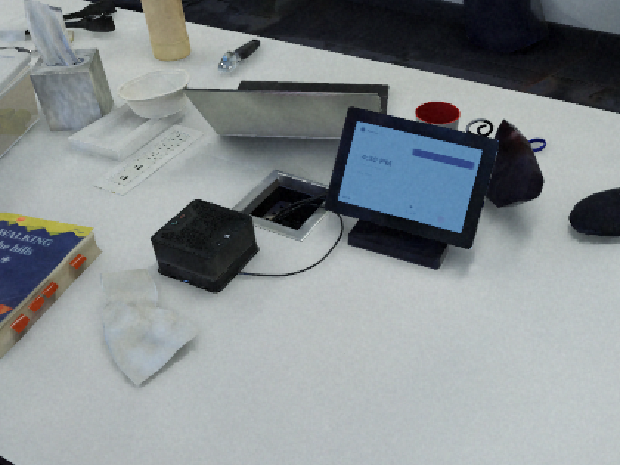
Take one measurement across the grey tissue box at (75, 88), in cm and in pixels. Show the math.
Actual size: about 14.4 cm
Endpoints: (38, 99), (106, 79)
Size in the image = sqrt((106 - 38)^2 + (99 - 79)^2) = 71 px
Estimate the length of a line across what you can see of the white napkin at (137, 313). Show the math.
Actual size: about 9.9 cm
Endpoints: (106, 341), (157, 297)
Size in the image = sqrt((157 - 106)^2 + (341 - 297)^2) = 67 px
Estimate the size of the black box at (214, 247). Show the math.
Actual size: about 14.8 cm
Endpoints: (161, 228), (250, 261)
Size in the image = sqrt((250 - 161)^2 + (261 - 228)^2) = 95 px
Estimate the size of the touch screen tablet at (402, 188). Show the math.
Actual size: about 26.1 cm
Endpoints: (332, 171), (482, 208)
Size in the image = sqrt((482 - 332)^2 + (208 - 171)^2) = 154 px
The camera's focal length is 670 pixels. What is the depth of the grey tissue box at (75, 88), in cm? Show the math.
Depth = focal length * actual size / size in the image = 670 * 14.4 / 71 = 135.9 cm
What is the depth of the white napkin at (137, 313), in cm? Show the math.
Depth = focal length * actual size / size in the image = 670 * 9.9 / 67 = 99.0 cm
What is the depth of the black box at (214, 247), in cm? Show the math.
Depth = focal length * actual size / size in the image = 670 * 14.8 / 95 = 104.4 cm
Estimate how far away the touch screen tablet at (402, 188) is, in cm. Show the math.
Depth = focal length * actual size / size in the image = 670 * 26.1 / 154 = 113.6 cm
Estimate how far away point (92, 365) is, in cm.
93.9
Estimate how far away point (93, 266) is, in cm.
109.2
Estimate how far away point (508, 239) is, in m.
1.161
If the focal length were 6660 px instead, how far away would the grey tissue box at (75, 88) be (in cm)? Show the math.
Depth = focal length * actual size / size in the image = 6660 * 14.4 / 71 = 1350.8 cm
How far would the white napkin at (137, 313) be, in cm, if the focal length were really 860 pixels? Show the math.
Depth = focal length * actual size / size in the image = 860 * 9.9 / 67 = 127.1 cm
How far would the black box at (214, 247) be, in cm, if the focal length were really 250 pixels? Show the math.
Depth = focal length * actual size / size in the image = 250 * 14.8 / 95 = 38.9 cm
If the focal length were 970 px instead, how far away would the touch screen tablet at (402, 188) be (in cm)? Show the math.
Depth = focal length * actual size / size in the image = 970 * 26.1 / 154 = 164.4 cm
